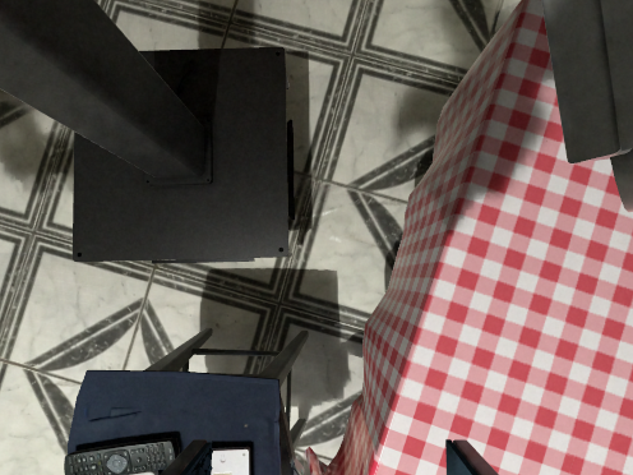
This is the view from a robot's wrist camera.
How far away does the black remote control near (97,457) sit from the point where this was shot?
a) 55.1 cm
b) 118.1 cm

a

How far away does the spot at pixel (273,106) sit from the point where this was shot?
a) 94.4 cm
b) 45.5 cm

a

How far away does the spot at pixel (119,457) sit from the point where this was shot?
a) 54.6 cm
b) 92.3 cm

a

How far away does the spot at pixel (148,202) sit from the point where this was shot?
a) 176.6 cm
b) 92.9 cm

b

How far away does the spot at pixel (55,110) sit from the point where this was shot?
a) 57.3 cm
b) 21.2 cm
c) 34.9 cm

a

